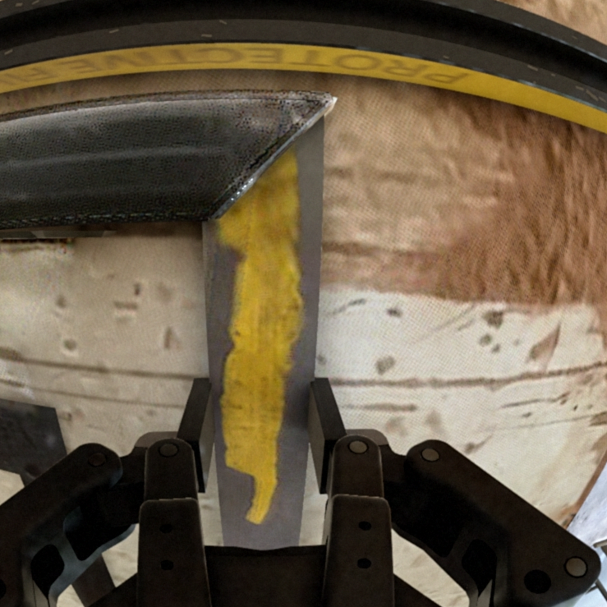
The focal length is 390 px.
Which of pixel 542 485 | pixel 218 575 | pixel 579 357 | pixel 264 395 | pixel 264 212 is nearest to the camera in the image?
pixel 218 575

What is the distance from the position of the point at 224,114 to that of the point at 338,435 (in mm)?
93

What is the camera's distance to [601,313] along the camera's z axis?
0.162 metres

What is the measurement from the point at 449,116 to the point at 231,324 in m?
0.110

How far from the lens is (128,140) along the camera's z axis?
95 mm

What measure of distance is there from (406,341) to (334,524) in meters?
0.099

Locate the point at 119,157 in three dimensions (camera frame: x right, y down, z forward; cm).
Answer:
(-5.1, -4.1, 9.6)

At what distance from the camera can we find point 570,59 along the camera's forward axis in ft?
0.352

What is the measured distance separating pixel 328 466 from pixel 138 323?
3.55 inches

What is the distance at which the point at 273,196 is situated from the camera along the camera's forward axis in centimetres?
11.2

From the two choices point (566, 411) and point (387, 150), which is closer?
point (387, 150)

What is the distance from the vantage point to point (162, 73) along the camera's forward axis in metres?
0.117

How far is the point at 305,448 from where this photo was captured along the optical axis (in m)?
0.144

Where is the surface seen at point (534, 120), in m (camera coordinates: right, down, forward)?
(0.097, -0.073, 0.132)

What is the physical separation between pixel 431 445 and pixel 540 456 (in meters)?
0.145

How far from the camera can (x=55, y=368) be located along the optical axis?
0.148 m

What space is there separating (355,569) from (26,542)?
6.5 centimetres

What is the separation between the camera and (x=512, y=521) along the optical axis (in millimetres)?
69

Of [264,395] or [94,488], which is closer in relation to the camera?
[94,488]

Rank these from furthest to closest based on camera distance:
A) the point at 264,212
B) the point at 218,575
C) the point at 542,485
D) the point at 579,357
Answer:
the point at 542,485 → the point at 579,357 → the point at 264,212 → the point at 218,575

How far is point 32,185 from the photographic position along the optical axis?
3.74 inches

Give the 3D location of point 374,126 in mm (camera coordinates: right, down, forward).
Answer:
(26, -62, 129)

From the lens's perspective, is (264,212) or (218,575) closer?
(218,575)
